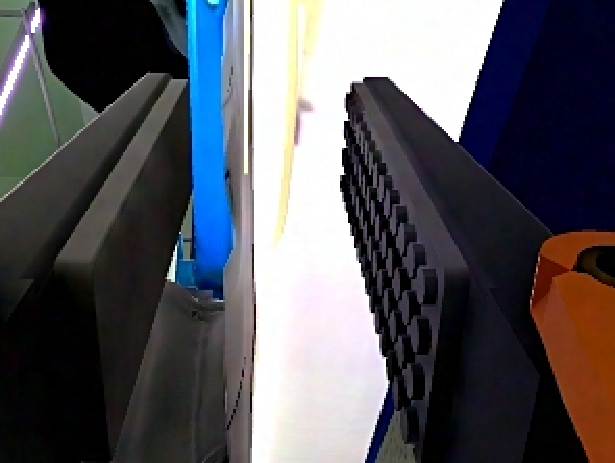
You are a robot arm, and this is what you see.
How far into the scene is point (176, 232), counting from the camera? 9.3 cm
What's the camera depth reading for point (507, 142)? 56.0 cm
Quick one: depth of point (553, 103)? 52.9 cm
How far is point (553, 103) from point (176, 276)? 76.3 cm
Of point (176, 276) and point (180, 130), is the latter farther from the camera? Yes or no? no
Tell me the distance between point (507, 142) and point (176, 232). 51.0 cm
